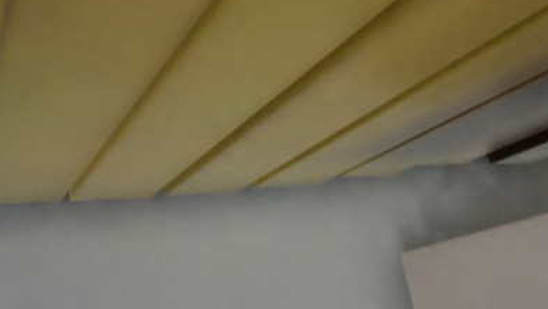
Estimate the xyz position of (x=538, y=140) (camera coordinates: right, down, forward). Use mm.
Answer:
(65, -3, 127)

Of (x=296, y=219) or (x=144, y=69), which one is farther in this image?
(x=296, y=219)

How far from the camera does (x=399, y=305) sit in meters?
0.136

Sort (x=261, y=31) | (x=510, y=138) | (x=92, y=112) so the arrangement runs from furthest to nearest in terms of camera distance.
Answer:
(x=510, y=138) > (x=92, y=112) > (x=261, y=31)

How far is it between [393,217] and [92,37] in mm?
99

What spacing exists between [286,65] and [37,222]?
8.8cm

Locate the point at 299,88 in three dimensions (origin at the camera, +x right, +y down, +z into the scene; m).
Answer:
(0.004, -0.010, 0.080)

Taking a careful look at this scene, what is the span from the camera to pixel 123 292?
131mm

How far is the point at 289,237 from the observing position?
5.43 inches

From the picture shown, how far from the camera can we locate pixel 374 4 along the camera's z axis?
0.062 metres

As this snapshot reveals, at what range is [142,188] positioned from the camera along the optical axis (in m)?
0.127

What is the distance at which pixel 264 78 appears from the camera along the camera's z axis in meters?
0.078

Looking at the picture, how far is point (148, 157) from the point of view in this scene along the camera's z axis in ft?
0.345

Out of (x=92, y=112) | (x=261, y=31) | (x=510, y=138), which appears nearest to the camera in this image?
(x=261, y=31)

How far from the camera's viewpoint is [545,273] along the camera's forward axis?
9.5cm

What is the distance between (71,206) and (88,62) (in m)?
0.074

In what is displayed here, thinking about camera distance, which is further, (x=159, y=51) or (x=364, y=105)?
(x=364, y=105)

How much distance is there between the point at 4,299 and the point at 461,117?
10.8 centimetres

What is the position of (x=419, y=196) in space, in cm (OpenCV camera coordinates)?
(4.0, 1.2, 14.4)

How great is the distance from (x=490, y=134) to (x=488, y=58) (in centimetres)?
4.9

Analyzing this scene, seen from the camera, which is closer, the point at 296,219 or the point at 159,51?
the point at 159,51

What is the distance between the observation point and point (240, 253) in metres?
0.136
